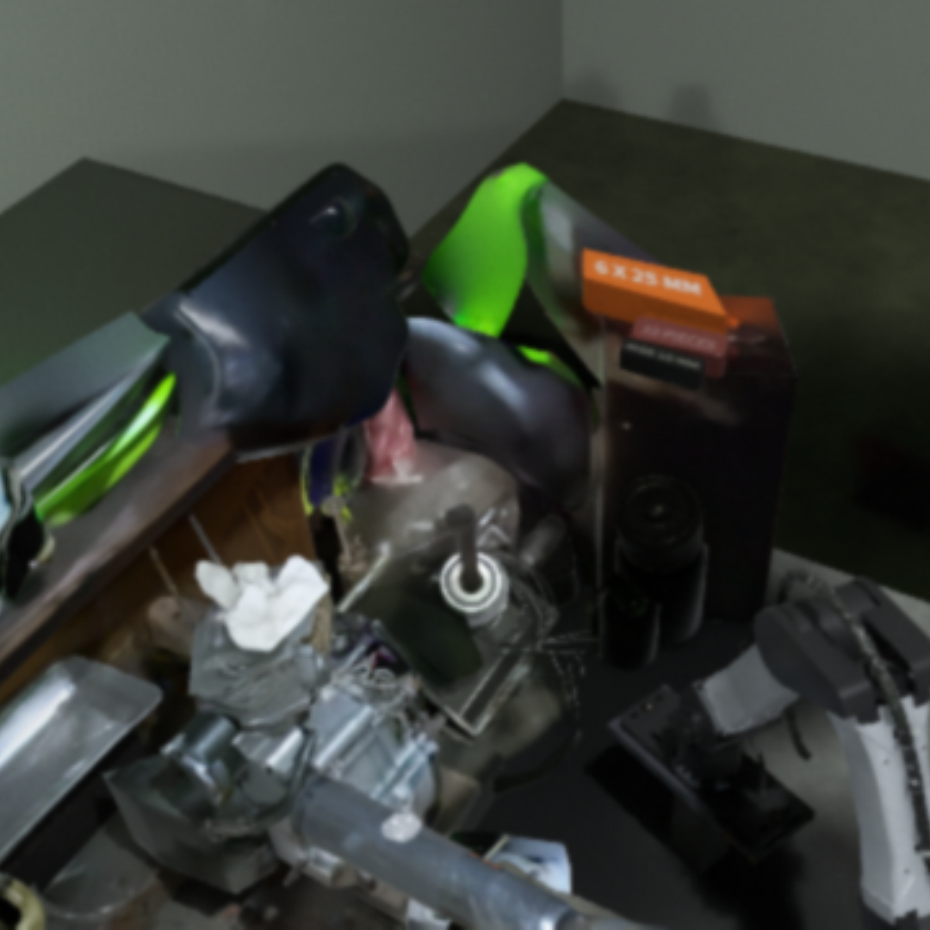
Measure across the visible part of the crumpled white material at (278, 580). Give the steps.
Physical span ≈ 9.5 cm
Edge pixels: (226, 612), (307, 563)
Span in pixels = √((307 − 226)² + (612 − 563)²) = 95 px
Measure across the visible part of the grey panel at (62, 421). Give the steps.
Physical span ≈ 8.7 cm
Edge pixels: (28, 369), (82, 452)
Span in pixels = √((82 − 28)² + (452 − 369)²) = 99 px
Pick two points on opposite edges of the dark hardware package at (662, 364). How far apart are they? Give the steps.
Physical span ≈ 9.5 cm
Edge pixels: (620, 352), (705, 376)
Span in pixels = √((705 − 620)² + (376 − 352)²) = 88 px
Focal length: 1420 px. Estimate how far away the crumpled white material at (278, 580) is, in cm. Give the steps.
Distance from the camera = focal length × physical span / span in pixels = 1420 × 9.5 / 95 = 142.0 cm
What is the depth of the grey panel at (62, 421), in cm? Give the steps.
Distance from the camera = focal length × physical span / span in pixels = 1420 × 8.7 / 99 = 124.8 cm
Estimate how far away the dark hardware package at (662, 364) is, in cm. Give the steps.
Distance from the camera = focal length × physical span / span in pixels = 1420 × 9.5 / 88 = 153.3 cm
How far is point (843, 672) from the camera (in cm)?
105.1
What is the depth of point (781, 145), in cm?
267.5
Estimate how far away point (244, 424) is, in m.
1.308
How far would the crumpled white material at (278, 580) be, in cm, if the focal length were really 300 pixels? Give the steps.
Distance from the camera = focal length × physical span / span in pixels = 300 × 9.5 / 95 = 30.0 cm
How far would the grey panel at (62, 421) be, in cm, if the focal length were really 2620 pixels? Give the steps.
Distance from the camera = focal length × physical span / span in pixels = 2620 × 8.7 / 99 = 230.2 cm
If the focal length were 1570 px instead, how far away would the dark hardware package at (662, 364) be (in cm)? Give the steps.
Distance from the camera = focal length × physical span / span in pixels = 1570 × 9.5 / 88 = 169.5 cm
